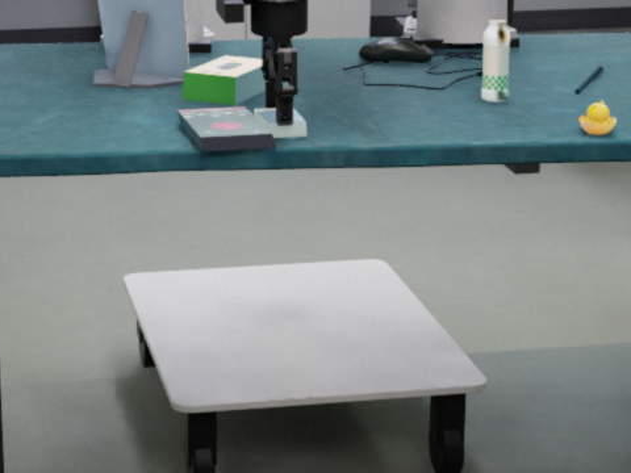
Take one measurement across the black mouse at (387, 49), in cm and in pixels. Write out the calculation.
Real size ~ 11.4 cm
Endpoints: (359, 49), (432, 49)
Size in the image = 432 - 359 = 73 px
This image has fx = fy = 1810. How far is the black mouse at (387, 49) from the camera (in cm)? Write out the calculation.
Distance = focal length * real size / size in the image = 1810 * 11.4 / 73 = 282.7 cm
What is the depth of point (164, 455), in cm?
321.1
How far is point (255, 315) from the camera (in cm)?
336.9
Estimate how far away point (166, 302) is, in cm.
344.2
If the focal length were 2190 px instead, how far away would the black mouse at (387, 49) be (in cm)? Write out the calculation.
Distance = focal length * real size / size in the image = 2190 * 11.4 / 73 = 342.0 cm
